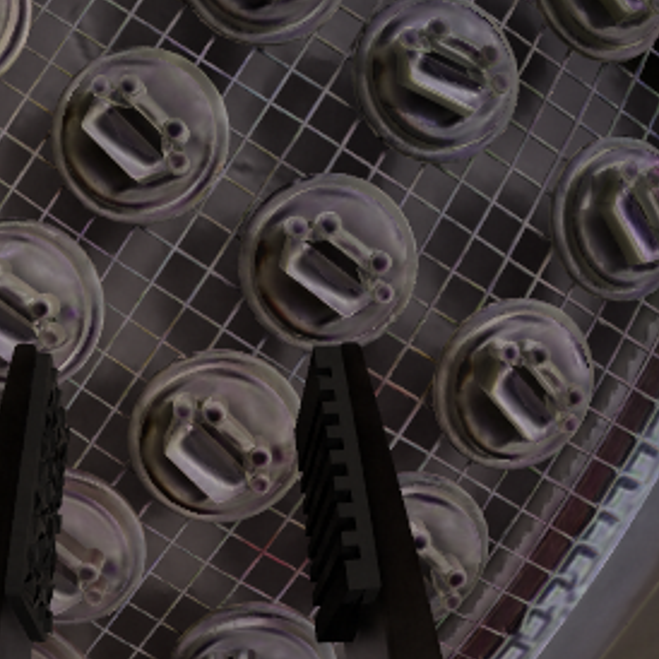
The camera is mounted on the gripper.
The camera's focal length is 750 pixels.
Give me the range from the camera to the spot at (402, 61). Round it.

26 cm

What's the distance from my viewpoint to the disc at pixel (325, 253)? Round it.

27 cm

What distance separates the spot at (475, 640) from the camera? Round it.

35 cm

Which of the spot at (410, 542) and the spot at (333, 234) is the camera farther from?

the spot at (333, 234)

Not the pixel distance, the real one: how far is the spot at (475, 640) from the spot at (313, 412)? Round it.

29 cm

